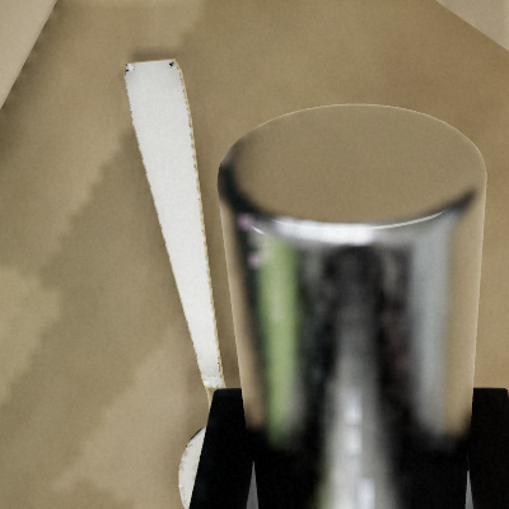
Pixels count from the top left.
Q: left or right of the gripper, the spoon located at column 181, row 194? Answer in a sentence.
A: Relative to the gripper, the spoon located at column 181, row 194 is on the left.
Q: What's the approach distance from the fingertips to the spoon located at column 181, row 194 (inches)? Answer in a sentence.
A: The fingertips would draw level with the spoon located at column 181, row 194 after a forward move of 3.7 in.
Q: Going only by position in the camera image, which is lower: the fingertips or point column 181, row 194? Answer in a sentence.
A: The fingertips are lower in the camera image.
